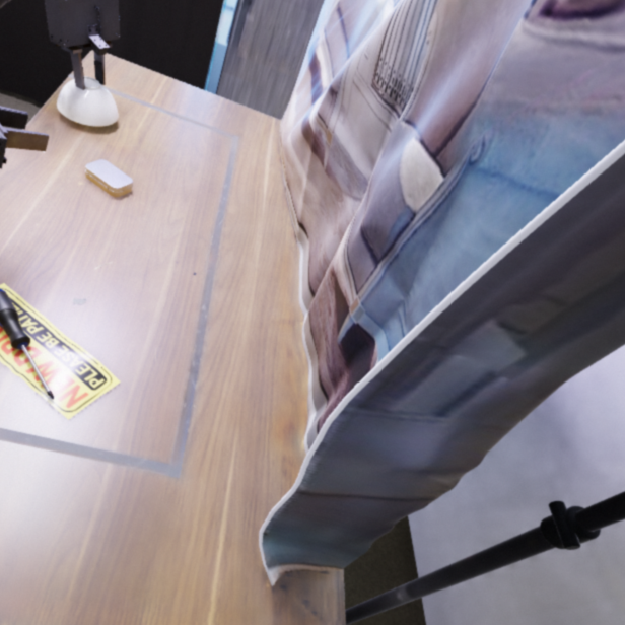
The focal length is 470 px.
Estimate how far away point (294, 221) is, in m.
1.103
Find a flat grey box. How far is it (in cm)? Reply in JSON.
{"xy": [99, 167], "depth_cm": 99.6}
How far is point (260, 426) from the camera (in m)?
0.762
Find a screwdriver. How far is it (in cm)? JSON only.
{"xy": [5, 308], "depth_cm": 70.1}
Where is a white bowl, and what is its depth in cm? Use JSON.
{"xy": [94, 103], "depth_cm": 107.1}
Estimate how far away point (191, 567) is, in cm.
60.1
